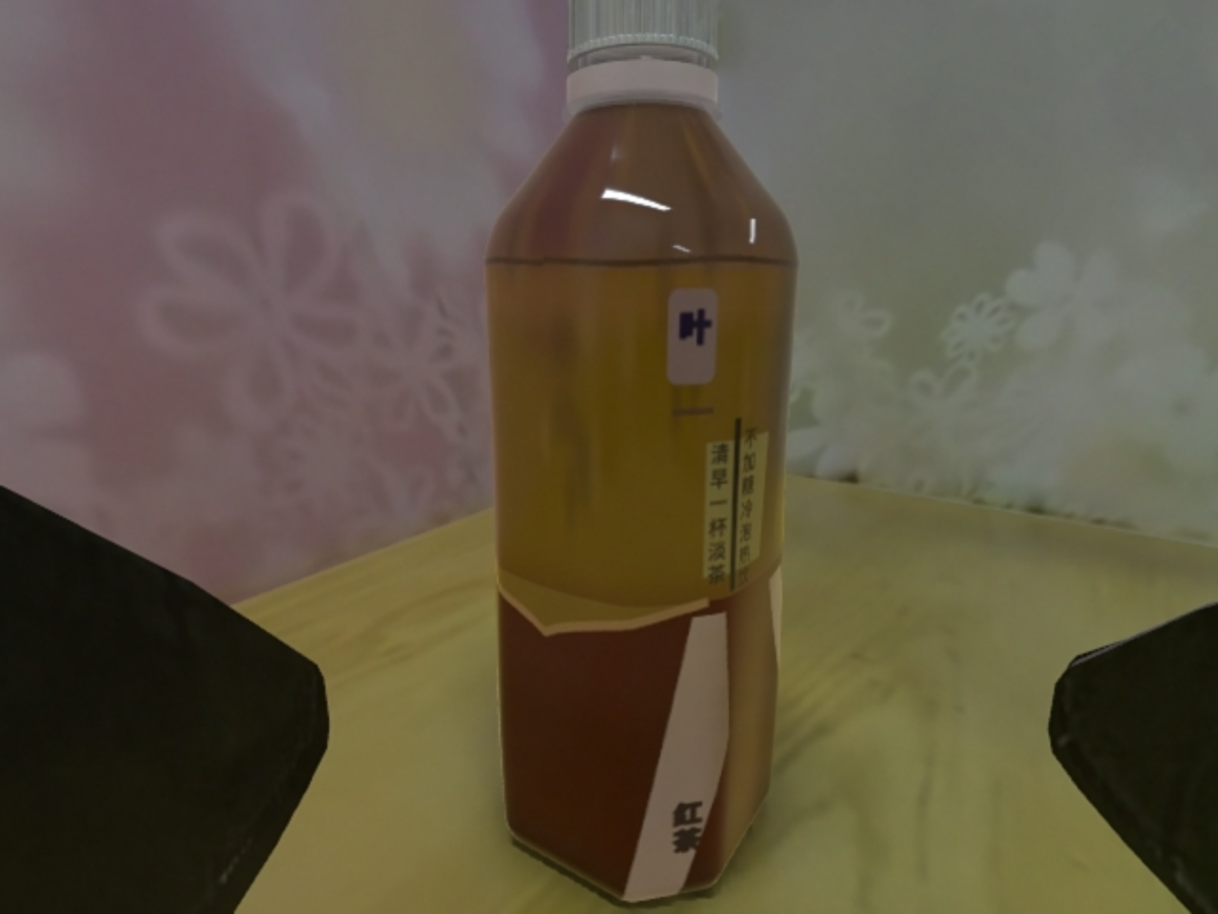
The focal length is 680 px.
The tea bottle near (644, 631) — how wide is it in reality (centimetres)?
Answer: roughly 6 cm
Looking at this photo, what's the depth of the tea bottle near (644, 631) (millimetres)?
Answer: roughly 129 mm
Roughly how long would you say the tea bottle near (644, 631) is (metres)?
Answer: roughly 0.17 m
